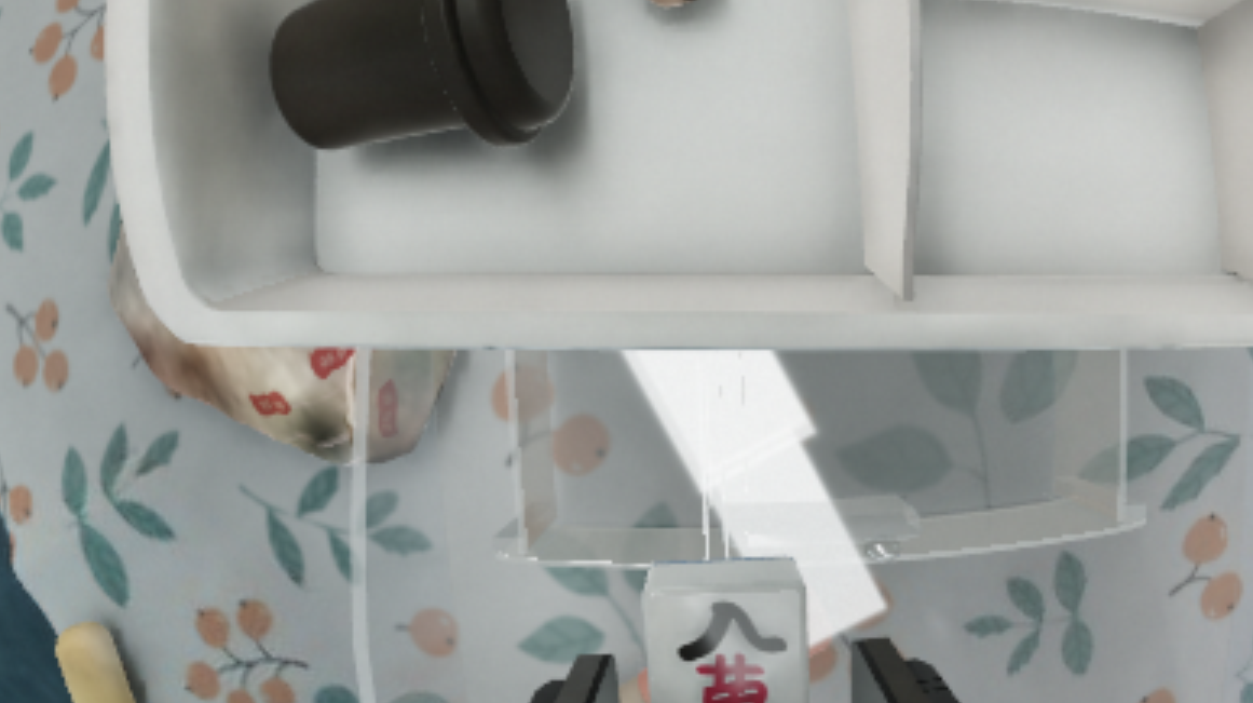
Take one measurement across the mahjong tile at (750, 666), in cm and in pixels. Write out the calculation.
Real size ≈ 3.2 cm
Endpoints: (647, 672), (809, 664)
Apparent size = √((809 − 647)² + (672 − 664)²) = 162 px
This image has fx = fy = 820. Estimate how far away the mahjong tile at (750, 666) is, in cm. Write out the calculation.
Distance = focal length × real size / apparent size = 820 × 3.2 / 162 = 16.2 cm
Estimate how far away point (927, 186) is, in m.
0.105
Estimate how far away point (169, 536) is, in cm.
30.5
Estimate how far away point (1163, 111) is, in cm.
10.3
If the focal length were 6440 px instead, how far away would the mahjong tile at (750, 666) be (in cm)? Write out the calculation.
Distance = focal length × real size / apparent size = 6440 × 3.2 / 162 = 127.2 cm
